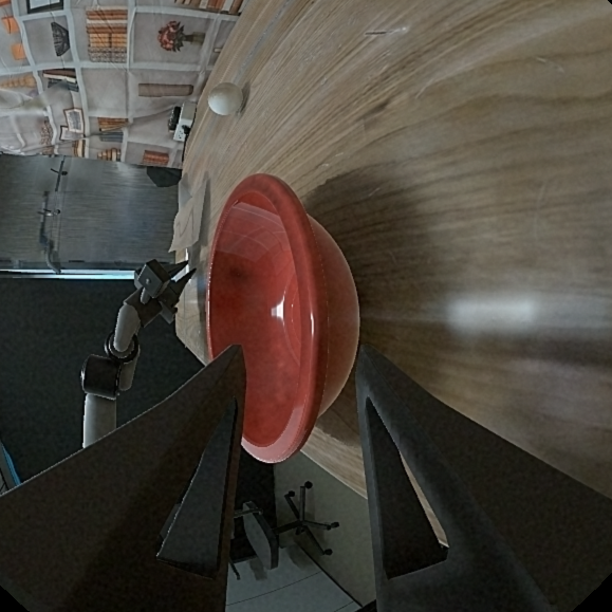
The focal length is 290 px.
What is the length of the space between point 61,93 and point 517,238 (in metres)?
1.046

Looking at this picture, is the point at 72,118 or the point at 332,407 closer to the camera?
the point at 332,407

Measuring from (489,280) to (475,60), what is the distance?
0.094 m

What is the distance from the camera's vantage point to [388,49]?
11.3 cm

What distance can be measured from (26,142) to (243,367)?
124.0cm

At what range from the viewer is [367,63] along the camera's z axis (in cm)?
12.9

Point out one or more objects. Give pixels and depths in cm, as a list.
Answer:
- red bowl (308,336): 9.5 cm
- white ball (229,98): 29.7 cm

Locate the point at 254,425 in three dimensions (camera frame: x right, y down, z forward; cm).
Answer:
(-3.2, 7.4, 16.9)

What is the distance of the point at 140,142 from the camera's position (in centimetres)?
83.0

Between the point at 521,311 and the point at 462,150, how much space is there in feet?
0.216

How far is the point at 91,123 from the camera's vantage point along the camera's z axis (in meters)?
0.621

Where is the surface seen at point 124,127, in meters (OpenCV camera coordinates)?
(-0.621, -0.599, 0.718)

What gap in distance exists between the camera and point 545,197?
68 millimetres

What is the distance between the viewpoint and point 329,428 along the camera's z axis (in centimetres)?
17.6

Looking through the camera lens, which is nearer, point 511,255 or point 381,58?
point 511,255

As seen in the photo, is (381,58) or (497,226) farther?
(381,58)

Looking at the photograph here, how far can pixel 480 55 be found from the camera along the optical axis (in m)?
0.073

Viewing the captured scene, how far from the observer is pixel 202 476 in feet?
0.198
